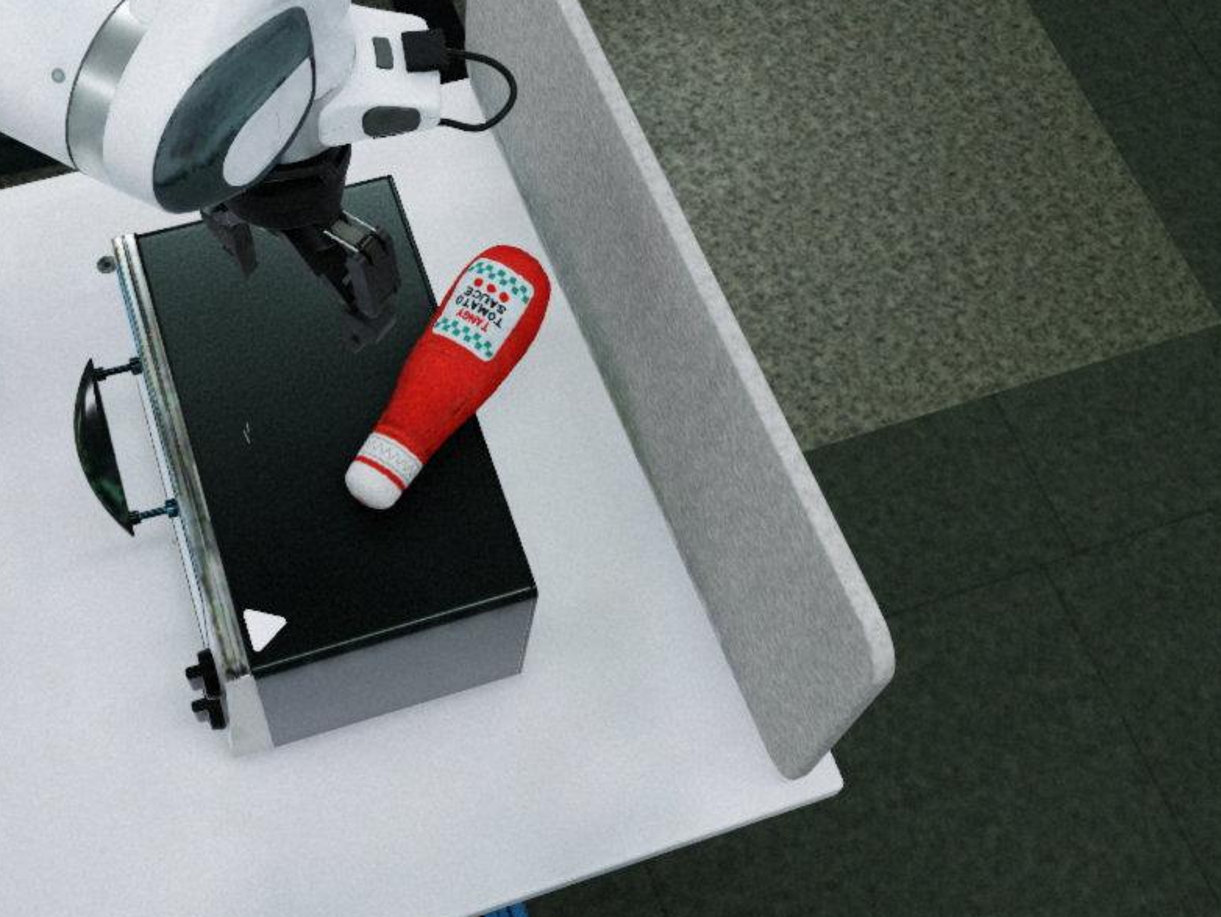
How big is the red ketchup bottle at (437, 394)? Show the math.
True size ~ 21.8 cm
Opposite edges: (365, 504), (530, 256)
Apparent size = sqrt((530 - 365)**2 + (504 - 256)**2) = 298 px
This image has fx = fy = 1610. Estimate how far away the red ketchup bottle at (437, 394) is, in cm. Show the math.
Depth = focal length * true size / apparent size = 1610 * 21.8 / 298 = 117.8 cm
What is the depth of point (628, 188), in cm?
120.9
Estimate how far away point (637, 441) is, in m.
1.396
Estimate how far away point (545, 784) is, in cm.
128.9
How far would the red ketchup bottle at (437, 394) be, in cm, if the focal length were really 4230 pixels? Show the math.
Depth = focal length * true size / apparent size = 4230 * 21.8 / 298 = 309.4 cm
